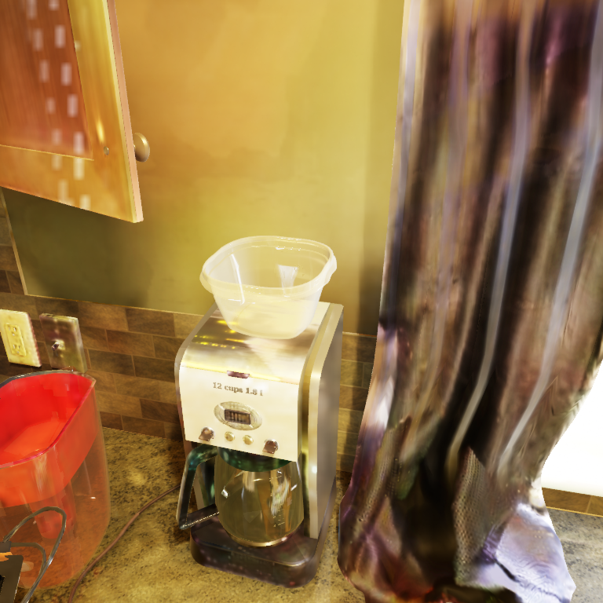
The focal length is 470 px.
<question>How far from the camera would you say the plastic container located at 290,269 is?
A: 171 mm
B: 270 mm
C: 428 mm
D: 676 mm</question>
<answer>D: 676 mm</answer>
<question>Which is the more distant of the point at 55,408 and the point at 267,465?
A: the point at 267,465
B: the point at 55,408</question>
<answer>B: the point at 55,408</answer>
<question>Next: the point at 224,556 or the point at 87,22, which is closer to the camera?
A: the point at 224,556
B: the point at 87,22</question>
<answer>B: the point at 87,22</answer>
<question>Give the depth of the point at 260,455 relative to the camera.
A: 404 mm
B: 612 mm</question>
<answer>B: 612 mm</answer>
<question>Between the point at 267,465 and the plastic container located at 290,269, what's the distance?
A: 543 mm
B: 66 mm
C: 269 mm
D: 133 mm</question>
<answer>C: 269 mm</answer>
